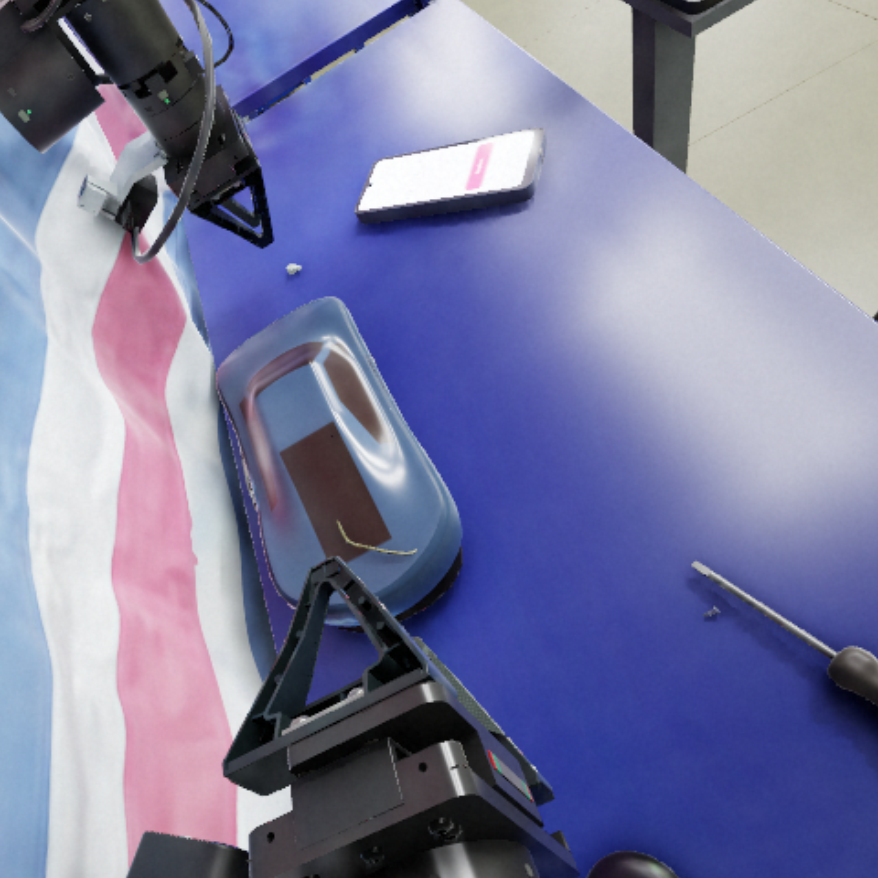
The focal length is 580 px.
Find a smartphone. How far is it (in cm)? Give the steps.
Pixel: (518, 156)
Opposite edges: (358, 197), (543, 162)
Span in the image = sqrt((543 - 358)^2 + (197 - 162)^2) = 188 px
Actual span: about 17.0 cm
Distance from the camera = focal length * actual span / span in the image = 580 * 17.0 / 188 = 52.4 cm
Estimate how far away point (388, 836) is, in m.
0.141
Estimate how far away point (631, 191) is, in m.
0.446
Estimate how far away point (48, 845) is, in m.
0.198
